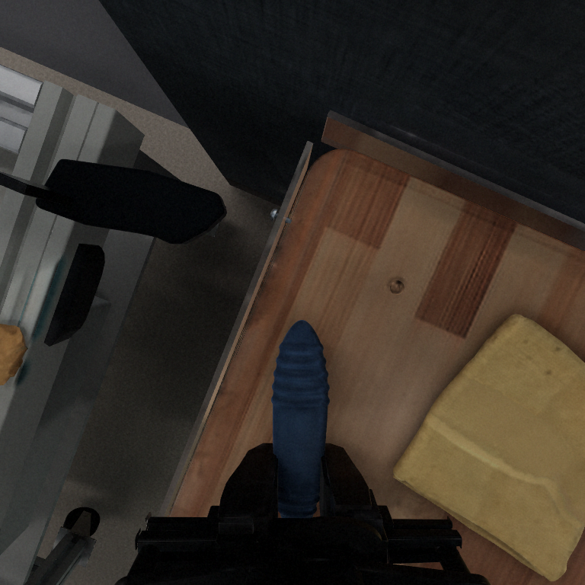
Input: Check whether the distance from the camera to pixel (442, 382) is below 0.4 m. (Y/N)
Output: Y
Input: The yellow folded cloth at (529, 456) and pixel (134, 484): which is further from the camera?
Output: Pixel (134, 484)
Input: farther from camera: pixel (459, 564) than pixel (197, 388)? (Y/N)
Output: N
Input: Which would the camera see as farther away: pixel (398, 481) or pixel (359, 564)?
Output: Pixel (398, 481)
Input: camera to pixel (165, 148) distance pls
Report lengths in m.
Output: 0.687 m
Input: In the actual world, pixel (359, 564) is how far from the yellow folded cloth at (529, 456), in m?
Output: 0.140 m
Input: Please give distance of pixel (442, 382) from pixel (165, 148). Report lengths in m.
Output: 0.657 m
